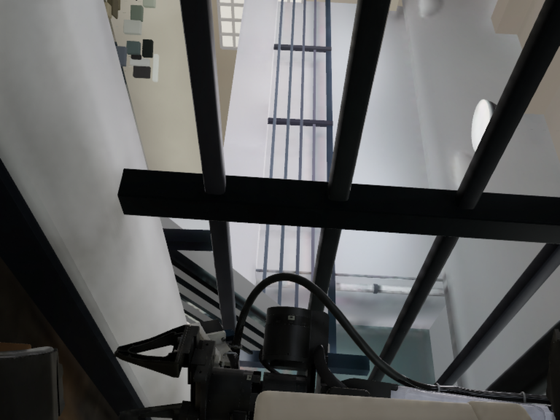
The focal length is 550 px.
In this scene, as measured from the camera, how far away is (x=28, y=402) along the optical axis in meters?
0.089

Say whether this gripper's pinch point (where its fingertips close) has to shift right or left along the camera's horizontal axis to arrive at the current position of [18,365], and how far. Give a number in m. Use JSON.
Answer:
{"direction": "left", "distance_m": 0.046}

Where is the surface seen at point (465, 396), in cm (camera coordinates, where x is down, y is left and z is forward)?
(20.3, -20.2, 60.2)

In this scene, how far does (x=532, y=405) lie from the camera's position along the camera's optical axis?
58.8 centimetres

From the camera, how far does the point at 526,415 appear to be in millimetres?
134

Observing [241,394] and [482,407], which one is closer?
[482,407]

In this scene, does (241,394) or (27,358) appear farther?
(241,394)

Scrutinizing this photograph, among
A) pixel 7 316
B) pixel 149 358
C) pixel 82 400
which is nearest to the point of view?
pixel 149 358

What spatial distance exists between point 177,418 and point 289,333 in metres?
0.167

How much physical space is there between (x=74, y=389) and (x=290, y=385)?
541mm

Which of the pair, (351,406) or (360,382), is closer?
(351,406)

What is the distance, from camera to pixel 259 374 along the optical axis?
0.609 metres

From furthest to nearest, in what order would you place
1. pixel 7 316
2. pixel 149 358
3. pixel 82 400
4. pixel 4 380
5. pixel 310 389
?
pixel 82 400 → pixel 7 316 → pixel 310 389 → pixel 149 358 → pixel 4 380

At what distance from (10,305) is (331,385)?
433 millimetres

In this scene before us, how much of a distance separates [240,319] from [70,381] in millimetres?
436

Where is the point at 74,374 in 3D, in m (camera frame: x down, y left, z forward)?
(0.285, 0.357, 0.958)

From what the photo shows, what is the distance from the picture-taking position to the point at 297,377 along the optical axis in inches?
23.62

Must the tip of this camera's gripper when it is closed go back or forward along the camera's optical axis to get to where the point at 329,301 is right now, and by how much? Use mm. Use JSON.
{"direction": "forward", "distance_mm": 461}

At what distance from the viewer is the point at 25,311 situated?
0.759m

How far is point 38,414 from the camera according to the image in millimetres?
93

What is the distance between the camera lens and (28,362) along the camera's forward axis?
8.9 centimetres

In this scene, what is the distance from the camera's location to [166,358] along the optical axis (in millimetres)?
559

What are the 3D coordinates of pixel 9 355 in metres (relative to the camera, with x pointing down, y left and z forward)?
(0.022, 0.041, 0.084)

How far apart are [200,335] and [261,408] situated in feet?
1.800

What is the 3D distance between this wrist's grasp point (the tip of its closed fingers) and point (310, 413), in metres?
0.031

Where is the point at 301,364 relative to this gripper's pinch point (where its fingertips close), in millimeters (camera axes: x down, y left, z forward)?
(137, -18, 494)

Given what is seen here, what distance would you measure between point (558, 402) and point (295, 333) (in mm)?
512
